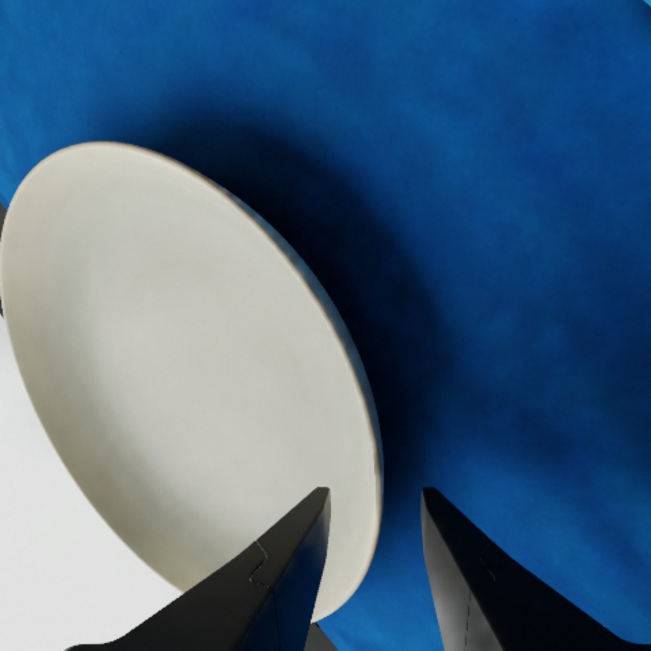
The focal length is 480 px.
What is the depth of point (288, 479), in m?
0.21
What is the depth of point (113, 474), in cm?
25.2
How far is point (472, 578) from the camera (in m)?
0.09
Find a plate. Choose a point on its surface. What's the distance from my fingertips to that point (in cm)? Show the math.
Where the fingertips would meet: at (375, 496), depth ≈ 14.5 cm
Plate: at (111, 300), depth ≈ 22.3 cm
Forward = object depth − fingertip depth = 22.3 − 14.5 = 7.8 cm
Right of the fingertips ≈ -12.3 cm
Down from the fingertips ≈ -6.3 cm
Total distance = √(forward² + right² + down²) = √(7.8² + (-12.3)² + (-6.3)²) = 15.9 cm
